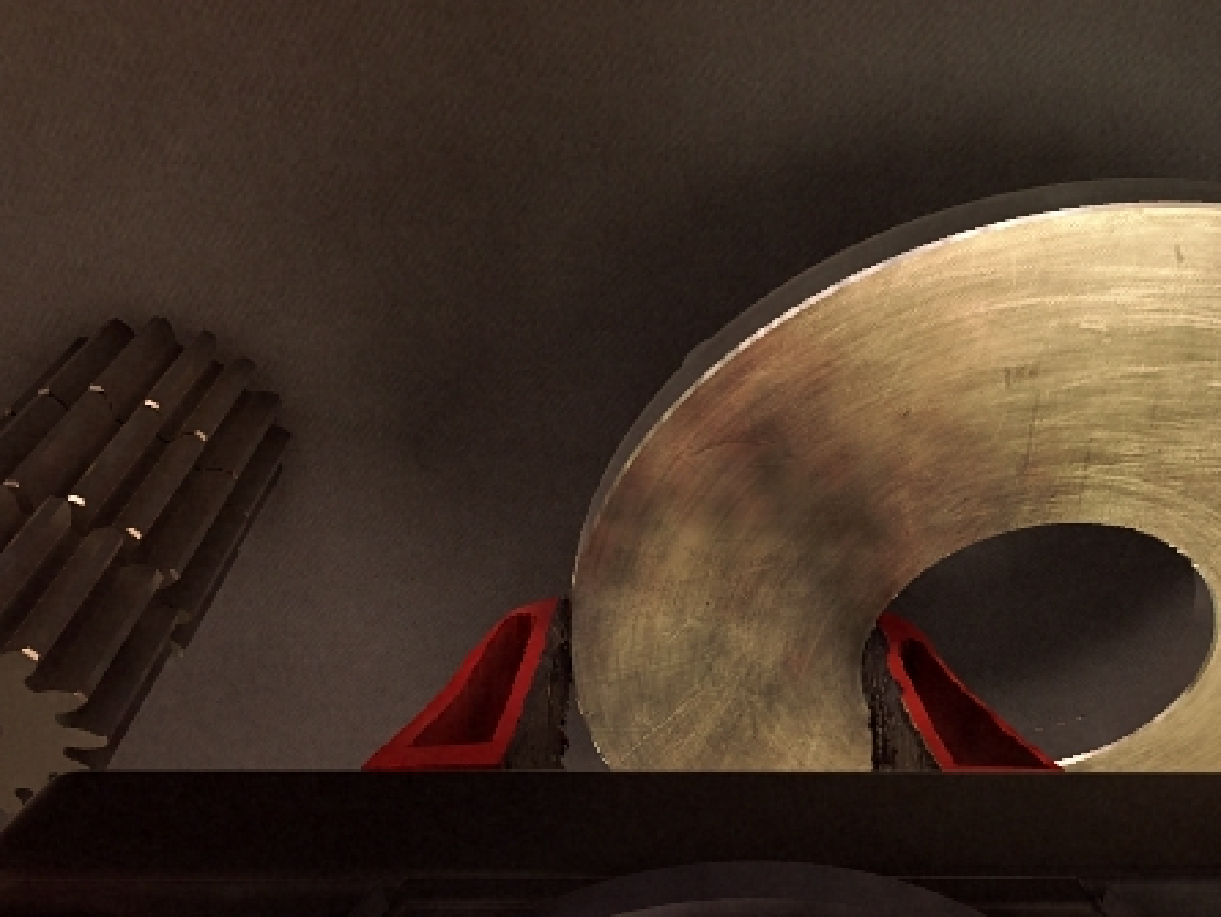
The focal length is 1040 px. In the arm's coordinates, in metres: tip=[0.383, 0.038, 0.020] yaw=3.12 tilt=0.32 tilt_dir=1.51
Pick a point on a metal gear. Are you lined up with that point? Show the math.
Metal gear: pixel (253, 458)
Spot straight below the gripper: (714, 440)
Error right in the picture ≈ -0.086 m
Error up in the picture ≈ 0.002 m
Picture right, in the arm's axes = (cos(yaw), sin(yaw)) = (cos(3.12), sin(3.12)) = (-1.000, 0.022)
Picture up, in the arm's axes = (-sin(yaw), cos(yaw)) = (-0.022, -1.000)
Move = error right × picture right + error up × picture up = -0.086 × (-1.000, 0.022) + 0.002 × (-0.022, -1.000) = (0.086, -0.004) m
Goal = tip + move = (0.383, 0.038) + (0.086, -0.004) = (0.469, 0.034) m
Distance to move = √(0.086² + (-0.004)²) = 0.086 m
Lined up (within 0.02 m)? 0.086 ≥ 0.02, so no
